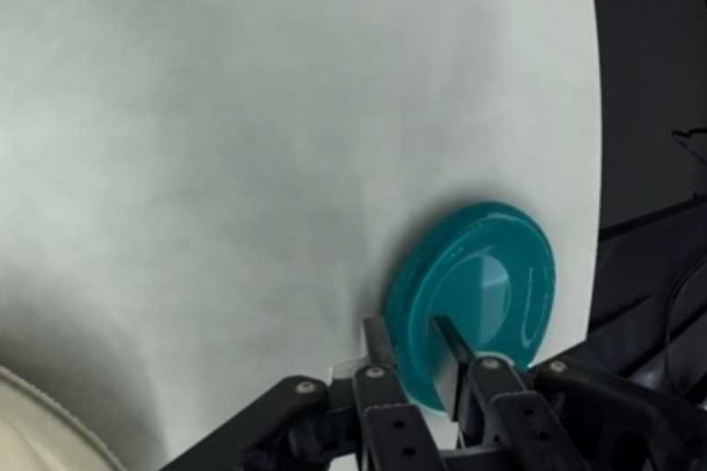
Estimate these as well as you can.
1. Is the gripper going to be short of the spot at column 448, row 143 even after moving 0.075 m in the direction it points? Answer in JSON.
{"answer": false}
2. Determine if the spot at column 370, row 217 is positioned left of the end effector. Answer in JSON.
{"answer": true}
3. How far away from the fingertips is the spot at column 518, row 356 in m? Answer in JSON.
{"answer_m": 0.086}
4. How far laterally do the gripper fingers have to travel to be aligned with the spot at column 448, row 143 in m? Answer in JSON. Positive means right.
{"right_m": 0.021}
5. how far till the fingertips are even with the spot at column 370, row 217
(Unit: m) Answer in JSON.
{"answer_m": 0.018}
